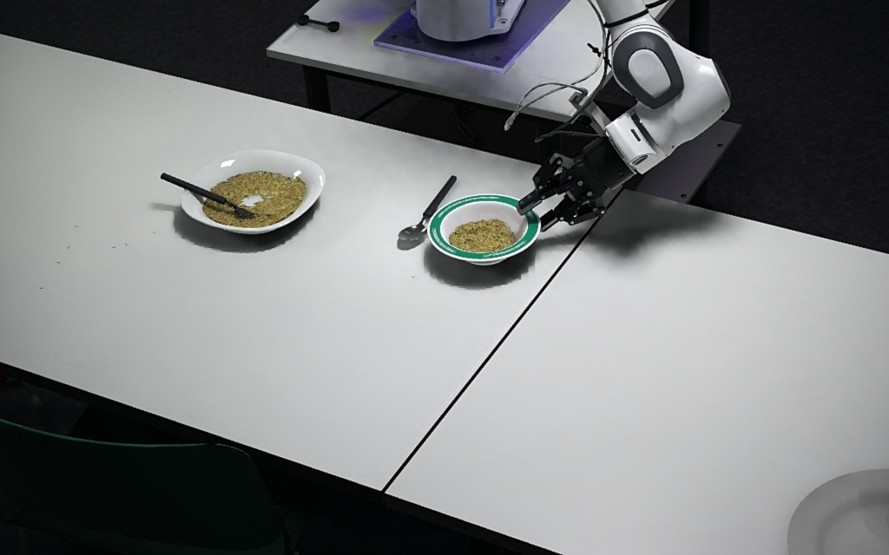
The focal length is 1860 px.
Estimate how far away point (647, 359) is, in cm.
255.0
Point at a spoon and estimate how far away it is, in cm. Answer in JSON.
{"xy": [411, 232], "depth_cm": 282.2}
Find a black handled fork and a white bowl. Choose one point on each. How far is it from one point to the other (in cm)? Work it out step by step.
Black handled fork: at (199, 191), depth: about 288.1 cm
White bowl: at (444, 224), depth: about 276.4 cm
Difference across the image: about 38.5 cm
Depth difference = 288.1 - 276.4 = 11.7 cm
Total distance = sqrt(difference across the image^2 + depth difference^2) = sqrt(38.5^2 + 11.7^2) = 40.2 cm
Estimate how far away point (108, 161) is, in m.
3.044
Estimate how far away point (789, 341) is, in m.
2.558
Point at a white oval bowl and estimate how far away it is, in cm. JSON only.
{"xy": [312, 171], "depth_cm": 291.1}
